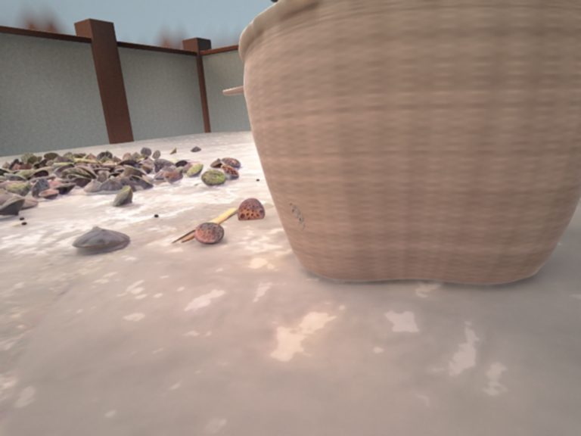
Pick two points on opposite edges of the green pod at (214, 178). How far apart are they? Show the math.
Real size ≈ 11.2 cm
Opposite edges: (201, 178), (226, 178)
Size in pixels = 226 - 201 = 25 px
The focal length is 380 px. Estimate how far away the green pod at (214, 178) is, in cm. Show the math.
Depth = focal length · real size / size in pixels = 380 · 11.2 / 25 = 170.2 cm
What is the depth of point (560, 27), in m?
0.466
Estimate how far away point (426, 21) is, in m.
0.468
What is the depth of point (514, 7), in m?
0.455
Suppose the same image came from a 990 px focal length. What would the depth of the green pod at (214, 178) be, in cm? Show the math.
Depth = focal length · real size / size in pixels = 990 · 11.2 / 25 = 443.5 cm
